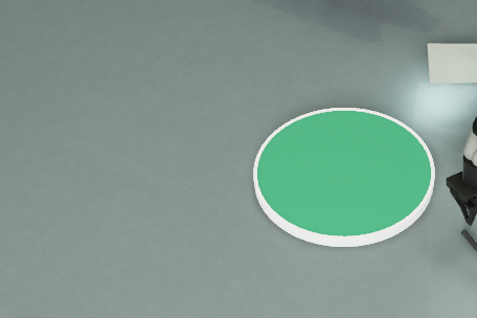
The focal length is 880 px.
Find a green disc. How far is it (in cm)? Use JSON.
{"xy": [317, 176], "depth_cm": 180.3}
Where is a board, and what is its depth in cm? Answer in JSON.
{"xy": [452, 67], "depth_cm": 205.8}
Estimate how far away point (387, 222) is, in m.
1.717
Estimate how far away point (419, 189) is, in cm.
177.4
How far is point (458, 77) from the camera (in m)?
2.032
